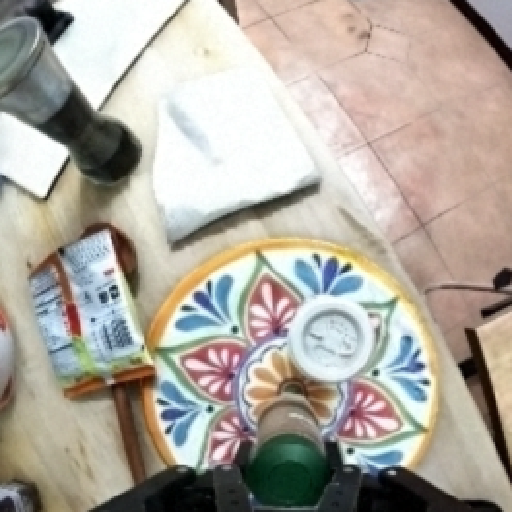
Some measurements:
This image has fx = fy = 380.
Please state the horizontal and vertical adjustment that aligns the gripper's axis with the small white shaker at (336, 346).
2.6 centimeters right / 6.2 centimeters up
What is the distance between the camera and the small white shaker at (336, 346)?
approximately 21.1 centimeters
How much more must the gripper move forward for its fingers to be level with the folded paper towel at (258, 161)?
approximately 12.2 centimeters
What is the depth gap between the gripper fingertips and the food packet at (74, 307), along the approach direction only?
approximately 9.7 centimeters
does the tool need to go right to center on the folded paper towel at (258, 161)
nope
Is the food packet at (74, 307) on the gripper's right or left side?
left
